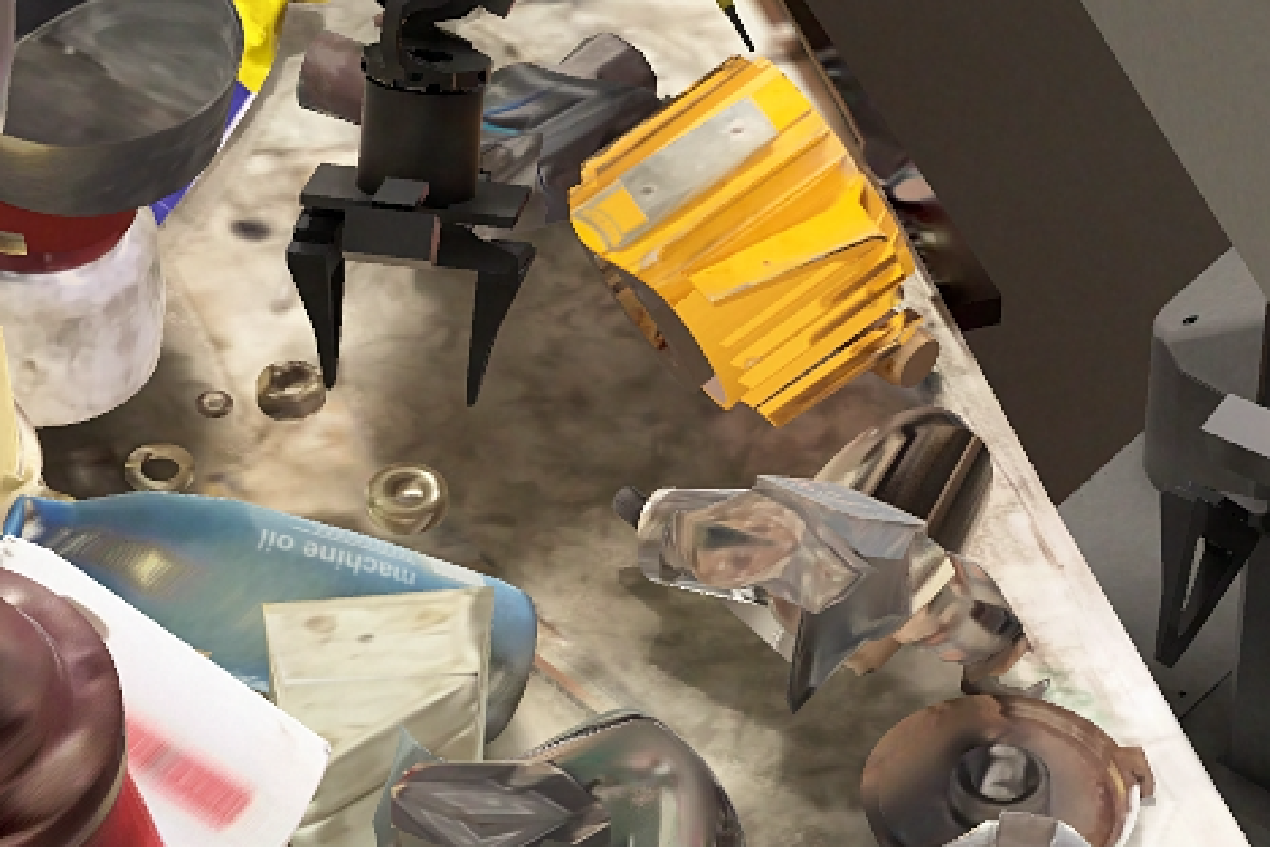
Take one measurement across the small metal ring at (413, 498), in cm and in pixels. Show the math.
Real size ≈ 3.9 cm
Endpoints: (367, 498), (447, 498)
Apparent size = 447 - 367 = 80 px
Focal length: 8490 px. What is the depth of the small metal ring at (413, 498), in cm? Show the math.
Distance from the camera = focal length · real size / apparent size = 8490 · 3.9 / 80 = 413.9 cm
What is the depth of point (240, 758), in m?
3.764
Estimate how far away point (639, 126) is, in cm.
411.3
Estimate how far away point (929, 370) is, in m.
4.184
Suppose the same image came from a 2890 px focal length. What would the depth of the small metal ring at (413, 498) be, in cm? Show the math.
Distance from the camera = focal length · real size / apparent size = 2890 · 3.9 / 80 = 140.9 cm
